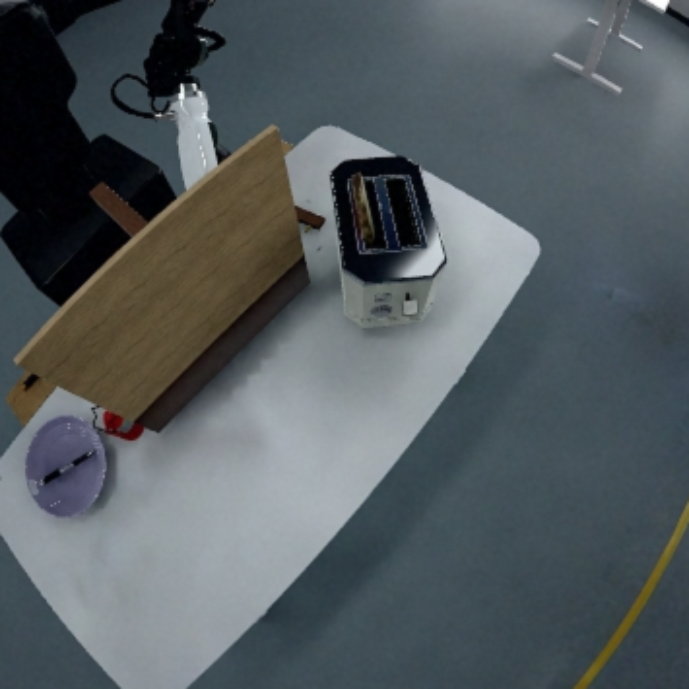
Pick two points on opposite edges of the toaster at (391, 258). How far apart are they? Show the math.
Physical span ≈ 28.9 cm
Edges: (379, 157), (400, 325)
Apparent span = √((400 - 379)² + (325 - 157)²) = 169 px
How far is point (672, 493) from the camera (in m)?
1.156
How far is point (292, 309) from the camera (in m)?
0.802
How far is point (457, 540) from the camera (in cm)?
124.2
